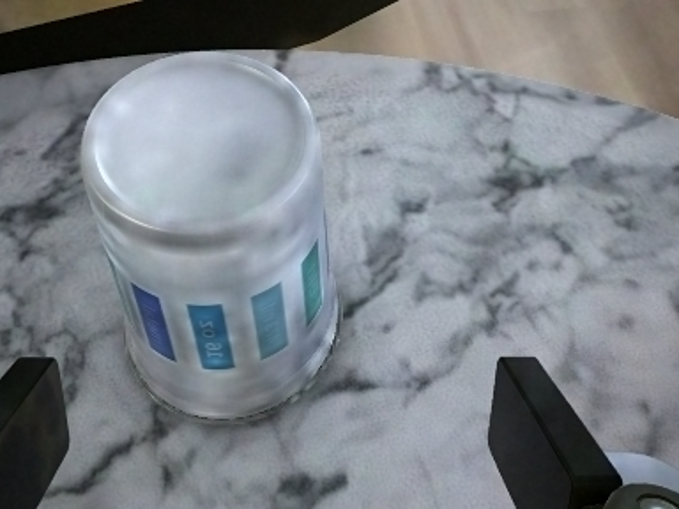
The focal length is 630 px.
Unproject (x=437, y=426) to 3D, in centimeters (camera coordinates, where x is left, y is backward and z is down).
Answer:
(-4.0, -26.3, 7.1)

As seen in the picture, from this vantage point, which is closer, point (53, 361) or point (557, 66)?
point (53, 361)

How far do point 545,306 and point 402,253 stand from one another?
6.9cm

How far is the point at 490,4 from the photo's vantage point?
1520 mm

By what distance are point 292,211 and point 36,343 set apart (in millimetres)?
163

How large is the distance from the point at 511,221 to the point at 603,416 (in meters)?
0.098

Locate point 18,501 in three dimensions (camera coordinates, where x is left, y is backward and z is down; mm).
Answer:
(53, -103, 41)

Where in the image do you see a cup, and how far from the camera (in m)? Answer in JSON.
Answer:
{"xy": [221, 297], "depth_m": 0.183}

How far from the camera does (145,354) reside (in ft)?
0.779

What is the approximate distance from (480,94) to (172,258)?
244 mm

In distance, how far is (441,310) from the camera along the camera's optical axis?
0.290 metres

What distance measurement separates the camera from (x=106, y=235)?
0.175 meters

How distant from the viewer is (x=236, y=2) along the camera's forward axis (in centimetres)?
39.9

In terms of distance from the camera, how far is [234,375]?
228 mm

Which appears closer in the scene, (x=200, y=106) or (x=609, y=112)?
(x=200, y=106)

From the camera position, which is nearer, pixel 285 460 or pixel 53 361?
pixel 53 361

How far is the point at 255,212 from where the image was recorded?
0.162 metres

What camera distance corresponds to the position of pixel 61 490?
0.789 feet
